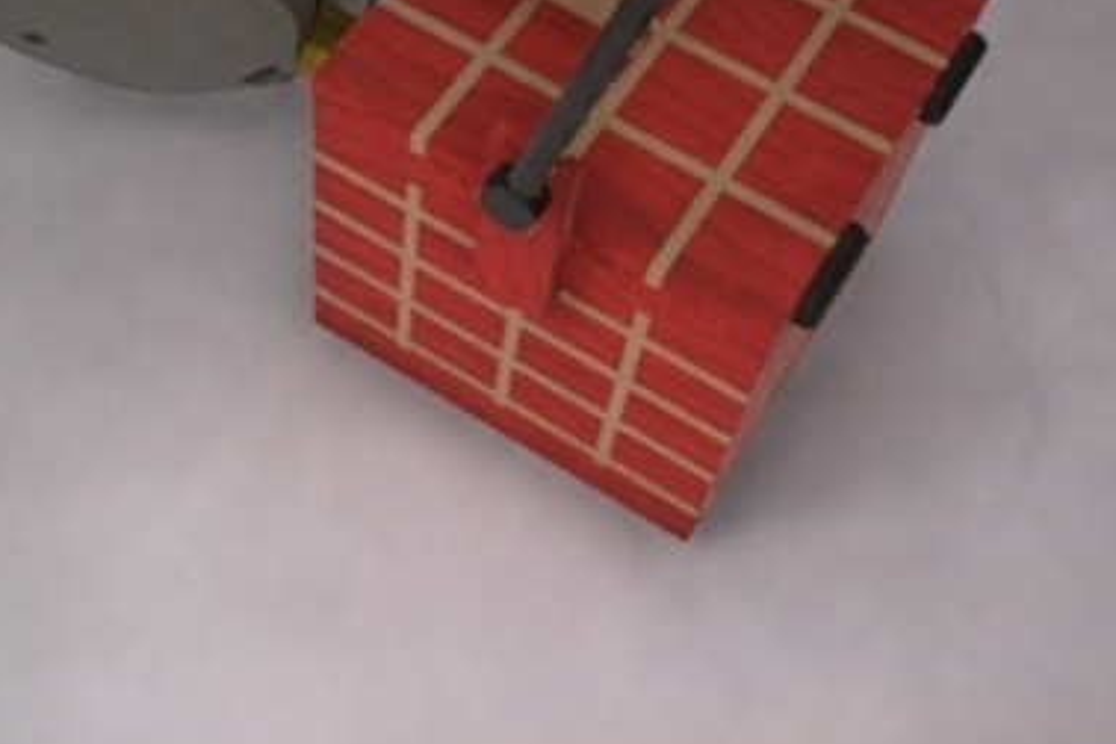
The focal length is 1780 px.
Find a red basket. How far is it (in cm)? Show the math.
Location: (659, 152)
Endpoints: (313, 215), (979, 63)
Size in the image = √((979 - 313)² + (215 - 63)²) = 683 px
Physical size ≈ 9.7 cm
Distance from the camera = focal length · physical size / size in the image = 1780 · 9.7 / 683 = 25.3 cm
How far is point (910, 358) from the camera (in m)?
0.297
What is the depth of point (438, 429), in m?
0.282
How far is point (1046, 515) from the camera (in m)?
0.284
